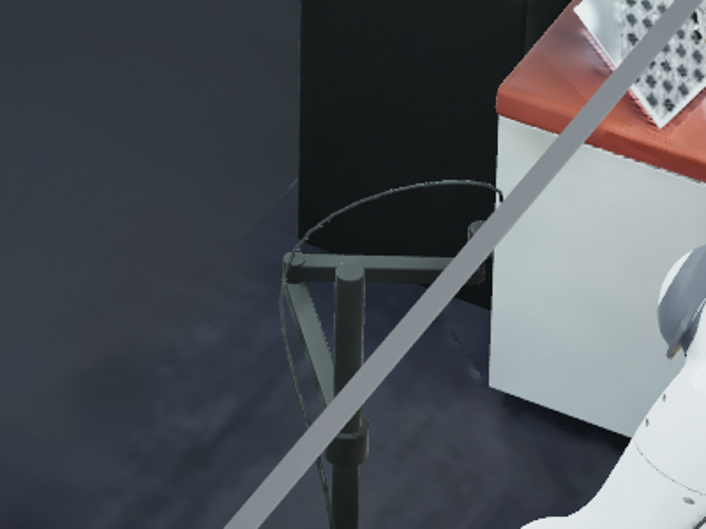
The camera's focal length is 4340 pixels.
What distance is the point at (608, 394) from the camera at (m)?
5.95 m
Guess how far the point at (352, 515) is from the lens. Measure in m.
4.41 m
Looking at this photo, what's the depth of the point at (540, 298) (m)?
5.90 m
